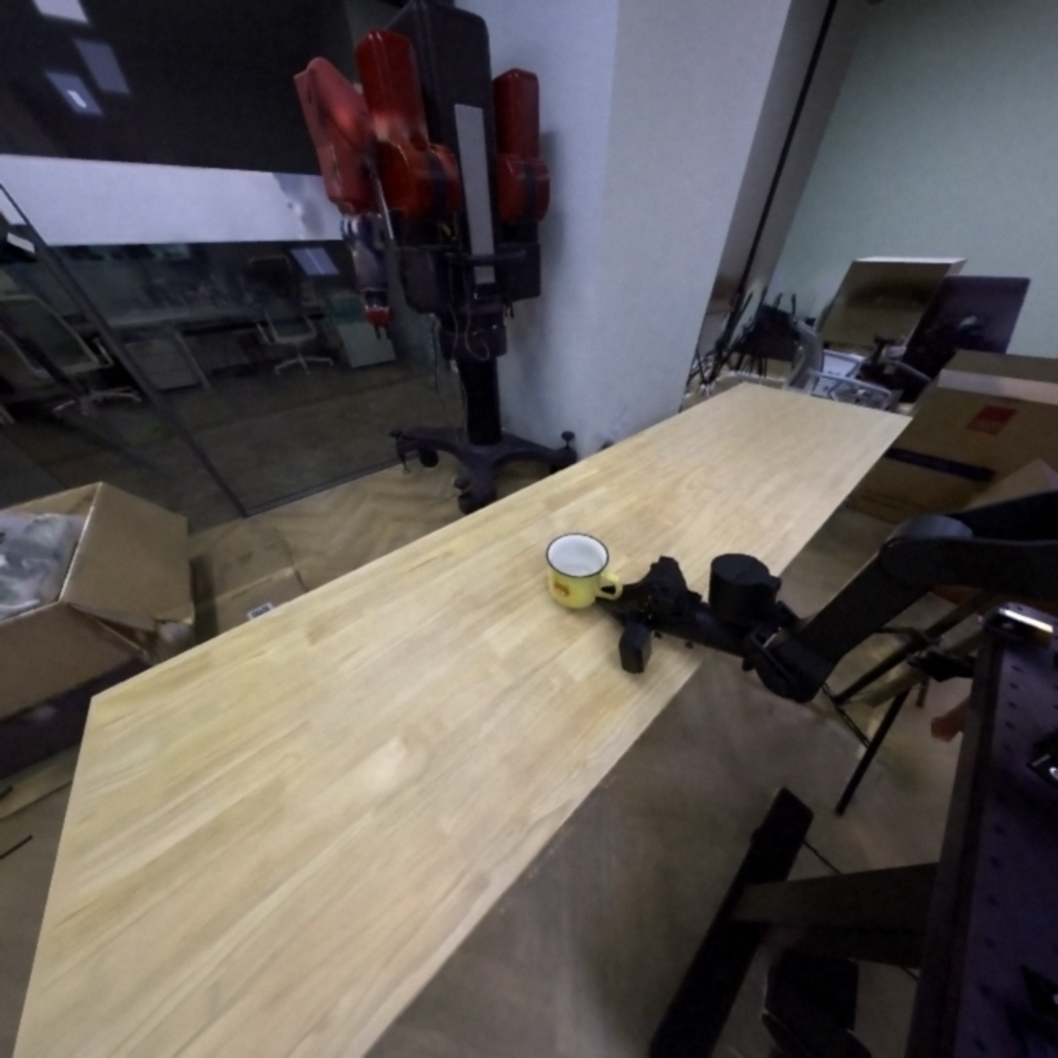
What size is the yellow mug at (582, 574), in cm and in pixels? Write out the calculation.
True size ≈ 11.7 cm
Opposite edges: (574, 533), (589, 604)
Apparent size = √((589 − 574)² + (604 − 533)²) = 73 px
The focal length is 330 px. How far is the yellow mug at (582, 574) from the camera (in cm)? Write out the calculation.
Depth = focal length × true size ÷ apparent size = 330 × 11.7 ÷ 73 = 52.9 cm
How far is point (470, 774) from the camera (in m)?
0.373
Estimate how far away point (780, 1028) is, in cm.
61.1
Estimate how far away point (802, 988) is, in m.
0.652
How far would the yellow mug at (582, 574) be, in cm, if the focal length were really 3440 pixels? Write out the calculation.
Depth = focal length × true size ÷ apparent size = 3440 × 11.7 ÷ 73 = 551.3 cm
